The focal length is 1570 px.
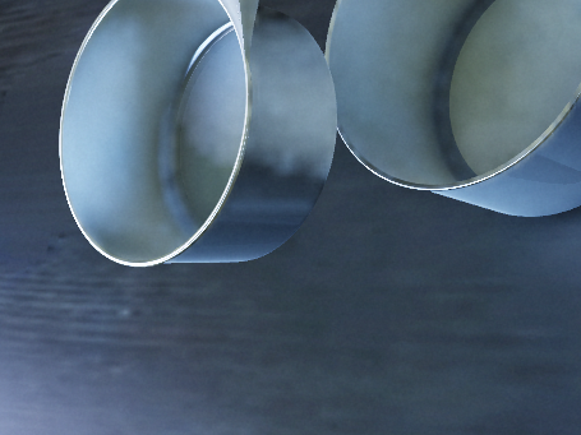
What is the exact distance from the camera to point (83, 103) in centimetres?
41.2

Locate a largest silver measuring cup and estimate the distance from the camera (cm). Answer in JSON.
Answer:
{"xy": [508, 5], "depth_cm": 44.4}

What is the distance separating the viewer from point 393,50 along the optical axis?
1.447ft

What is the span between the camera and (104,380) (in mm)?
517

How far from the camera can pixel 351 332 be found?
1.491 ft

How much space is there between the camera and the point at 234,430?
0.474 metres

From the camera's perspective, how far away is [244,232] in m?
0.376

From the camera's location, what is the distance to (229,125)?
1.349 feet

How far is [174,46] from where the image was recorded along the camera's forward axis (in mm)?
418

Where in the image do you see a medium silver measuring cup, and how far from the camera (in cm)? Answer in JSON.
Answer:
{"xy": [150, 151], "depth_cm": 42.5}

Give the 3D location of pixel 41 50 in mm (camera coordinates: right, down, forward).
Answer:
(-93, -63, 584)
